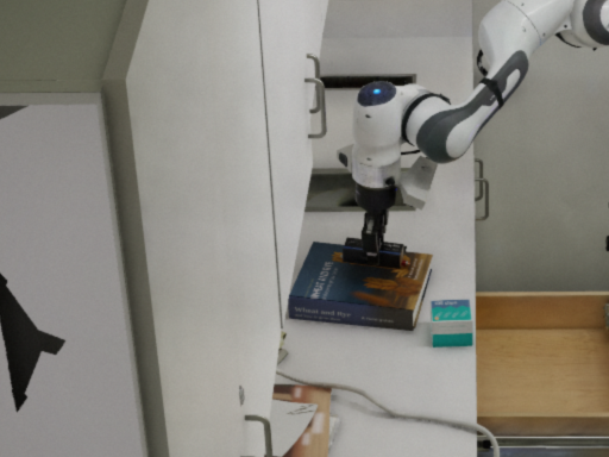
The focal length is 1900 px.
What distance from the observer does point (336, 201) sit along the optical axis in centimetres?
400.2

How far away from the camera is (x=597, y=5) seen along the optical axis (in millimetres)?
3414

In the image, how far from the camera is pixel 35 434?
165.3 cm

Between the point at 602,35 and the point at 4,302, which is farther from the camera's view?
the point at 602,35

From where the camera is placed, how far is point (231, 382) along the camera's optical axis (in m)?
2.139

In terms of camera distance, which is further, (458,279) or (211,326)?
(458,279)

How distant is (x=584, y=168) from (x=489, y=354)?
1083 millimetres

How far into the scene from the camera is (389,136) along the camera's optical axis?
132.03 inches

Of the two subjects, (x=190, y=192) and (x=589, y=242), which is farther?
(x=589, y=242)

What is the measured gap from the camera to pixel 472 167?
3.954 metres

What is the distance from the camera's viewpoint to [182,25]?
177.5 centimetres

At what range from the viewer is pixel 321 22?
344.0 cm

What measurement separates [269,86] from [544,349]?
1319mm

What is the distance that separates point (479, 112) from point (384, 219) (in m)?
0.290

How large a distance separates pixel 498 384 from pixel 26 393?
6.795 ft

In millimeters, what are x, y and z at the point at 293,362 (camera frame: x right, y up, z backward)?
(-20, -242, -3438)

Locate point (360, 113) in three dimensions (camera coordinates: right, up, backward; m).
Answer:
(0.099, 0.201, -3.339)
